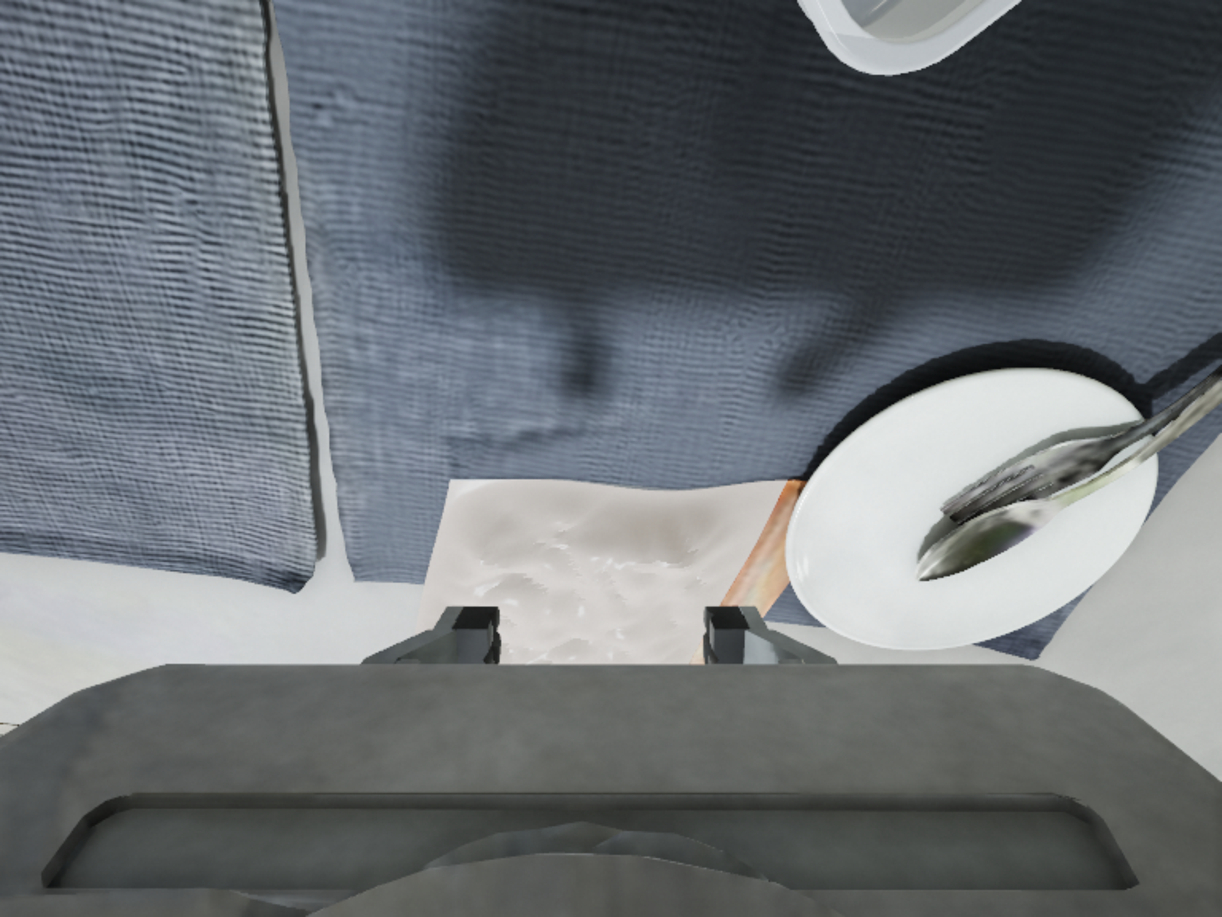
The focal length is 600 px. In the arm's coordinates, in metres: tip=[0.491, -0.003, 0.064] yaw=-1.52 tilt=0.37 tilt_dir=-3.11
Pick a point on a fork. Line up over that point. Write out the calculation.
Fork: at (1063, 457)
Where the gripper would land: (605, 481)
Error right in the image ≈ 0.169 m
Error up in the image ≈ 0.018 m
Image right, in the arm's axes = (cos(yaw), sin(yaw)) = (cos(-1.52), sin(-1.52)) = (0.051, -0.999)
Image up, in the arm's axes = (-sin(yaw), cos(yaw)) = (0.999, 0.051)
Move = error right * image right + error up * image up = 0.169 * (0.051, -0.999) + 0.018 * (0.999, 0.051) = (0.027, -0.168) m
Goal = tip + move = (0.491, -0.003) + (0.027, -0.168) = (0.518, -0.171) m
Length of the move = sqrt(0.027^2 + (-0.168)^2) = 0.170 m
Lined up already (within 0.02 m)? 0.170 >= 0.02, so no
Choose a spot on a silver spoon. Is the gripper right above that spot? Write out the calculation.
Silver spoon: at (1007, 529)
Where the gripper would land: (605, 481)
Error right in the image ≈ 0.160 m
Error up in the image ≈ -0.015 m
Image right, in the arm's axes = (cos(yaw), sin(yaw)) = (cos(-1.52), sin(-1.52)) = (0.051, -0.999)
Image up, in the arm's axes = (-sin(yaw), cos(yaw)) = (0.999, 0.051)
Move = error right * image right + error up * image up = 0.160 * (0.051, -0.999) + (-0.015) * (0.999, 0.051) = (-0.007, -0.161) m
Goal = tip + move = (0.491, -0.003) + (-0.007, -0.161) = (0.484, -0.164) m
Length of the move = sqrt((-0.007)^2 + (-0.161)^2) = 0.161 m
Lined up (within 0.02 m)? 0.161 >= 0.02, so no
